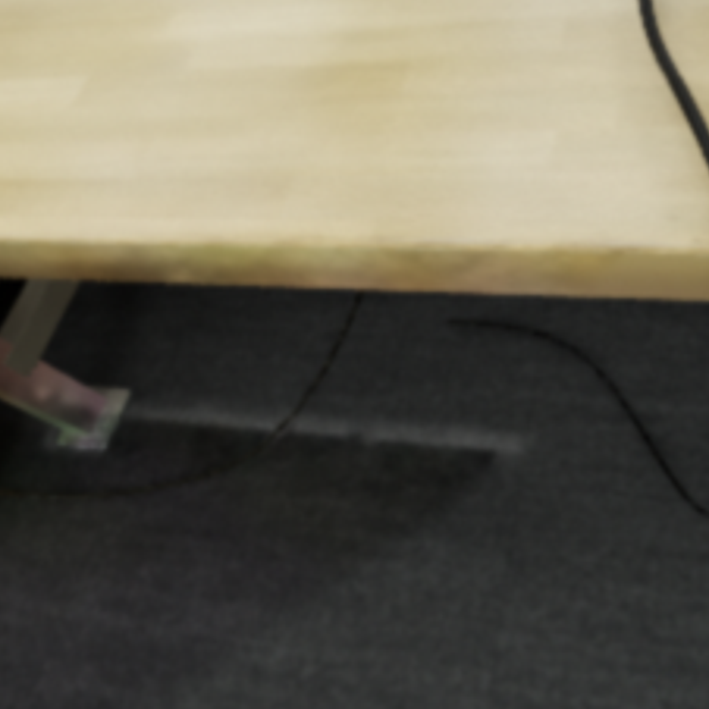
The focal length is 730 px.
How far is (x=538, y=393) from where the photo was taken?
3.360 feet

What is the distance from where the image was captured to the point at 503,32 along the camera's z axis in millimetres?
368

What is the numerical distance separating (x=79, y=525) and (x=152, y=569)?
5.98 inches

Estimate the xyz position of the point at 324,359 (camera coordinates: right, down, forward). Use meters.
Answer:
(-0.033, -0.002, 1.192)

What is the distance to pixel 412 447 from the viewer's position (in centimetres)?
106.9

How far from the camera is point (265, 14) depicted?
1.475 feet

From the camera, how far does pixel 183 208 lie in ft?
1.296

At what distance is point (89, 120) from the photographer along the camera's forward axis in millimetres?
459

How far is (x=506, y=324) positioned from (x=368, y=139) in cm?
74.6

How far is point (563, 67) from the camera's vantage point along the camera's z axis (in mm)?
342

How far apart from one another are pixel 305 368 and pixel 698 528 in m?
0.620

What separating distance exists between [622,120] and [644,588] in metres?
0.712

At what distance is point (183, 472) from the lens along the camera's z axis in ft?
3.946

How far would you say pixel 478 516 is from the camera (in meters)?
0.989

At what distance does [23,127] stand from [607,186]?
0.356 meters

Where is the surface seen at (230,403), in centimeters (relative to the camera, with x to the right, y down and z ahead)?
(-17.3, 6.3, 122.5)

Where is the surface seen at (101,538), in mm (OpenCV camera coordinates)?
(-338, 248, 1208)
